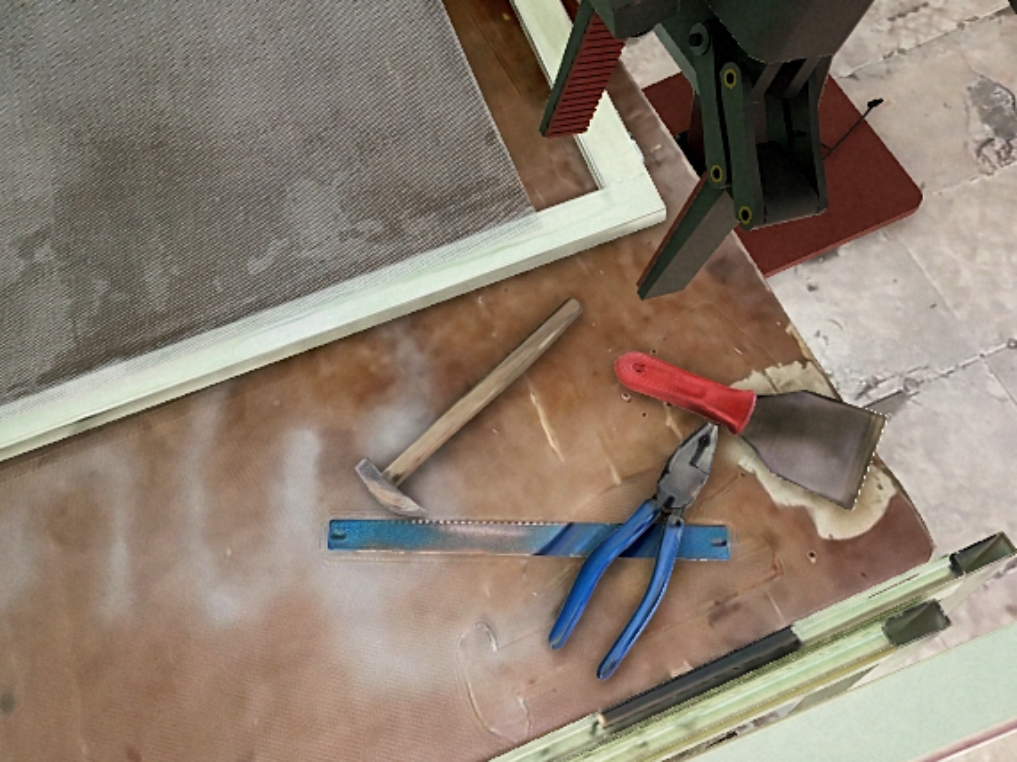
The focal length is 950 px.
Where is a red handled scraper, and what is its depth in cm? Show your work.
Pixel: (814, 444)
Endpoints: (614, 365), (870, 464)
Size in the image = sqrt((870 - 614)^2 + (464 - 365)^2) = 274 px
Real size: about 20.6 cm
Depth = focal length * real size / size in the image = 950 * 20.6 / 274 = 71.4 cm
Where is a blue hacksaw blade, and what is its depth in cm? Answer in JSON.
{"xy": [387, 533], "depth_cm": 76.7}
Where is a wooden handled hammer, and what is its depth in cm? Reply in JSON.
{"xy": [380, 483], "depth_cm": 77.0}
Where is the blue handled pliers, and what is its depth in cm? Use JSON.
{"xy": [675, 494], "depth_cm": 73.0}
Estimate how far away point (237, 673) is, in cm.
74.3
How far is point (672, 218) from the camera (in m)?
0.843
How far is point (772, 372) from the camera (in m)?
0.773
